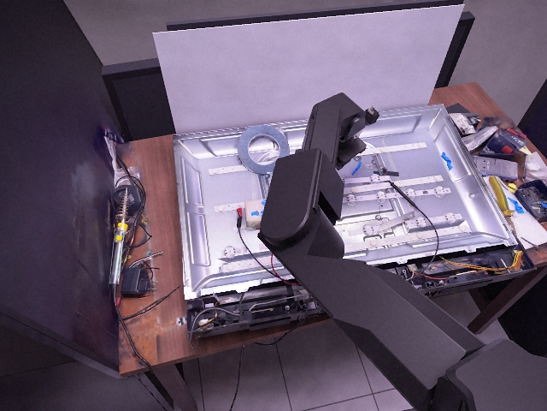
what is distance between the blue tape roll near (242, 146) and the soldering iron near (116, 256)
About 39 centimetres.
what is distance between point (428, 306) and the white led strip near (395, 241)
About 52 centimetres.
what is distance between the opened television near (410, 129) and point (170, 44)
About 65 centimetres.
